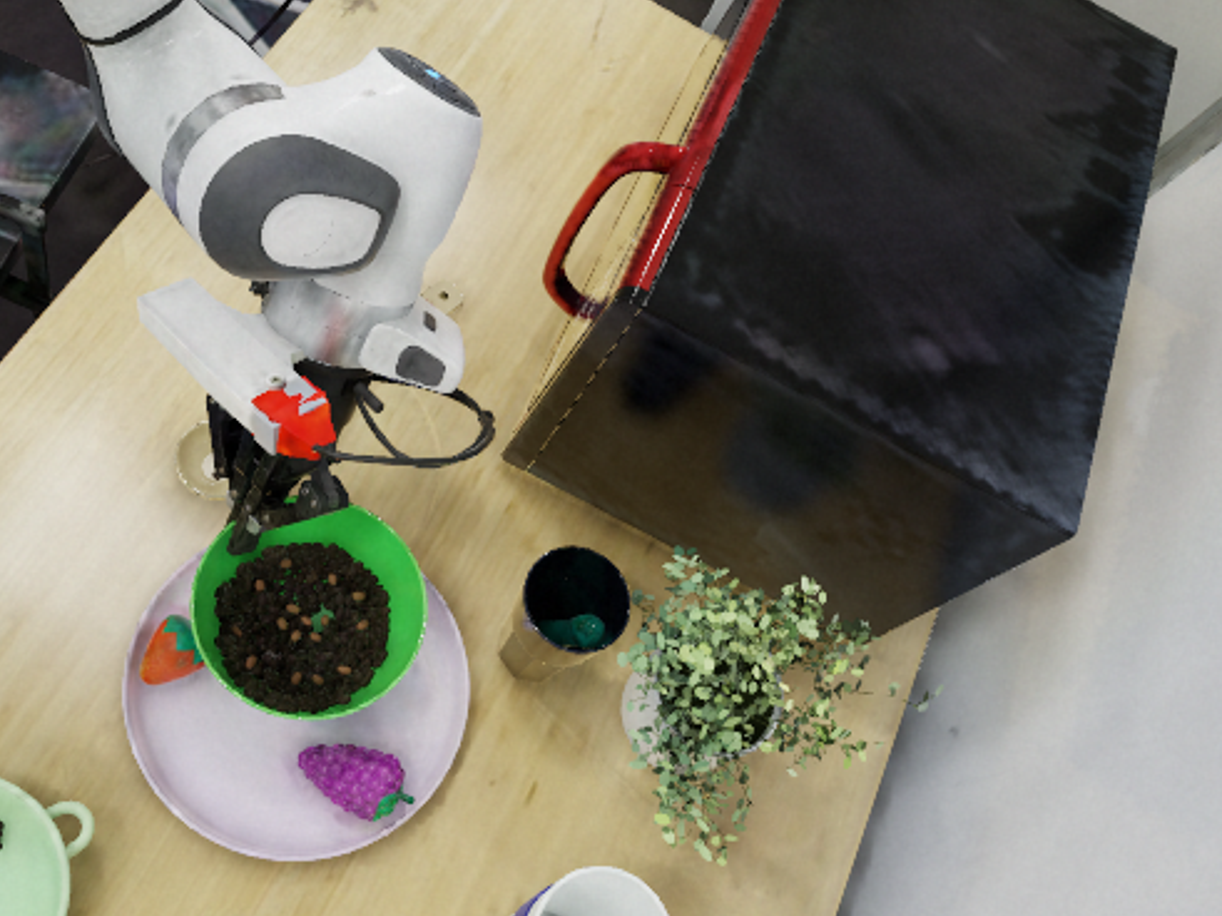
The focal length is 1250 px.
[request] How far does the purple toy food extend at its longest? Use cm. Digits only.
[reply] 7.1
[request] How wide is the purple toy food, for grasping purposes? Use cm. Digits only.
[reply] 4.4
[request] For the log: distance between the dark cup located at (573, 568) and the bright green bowl located at (357, 546)? Use cm. Digits only.
[reply] 15.7
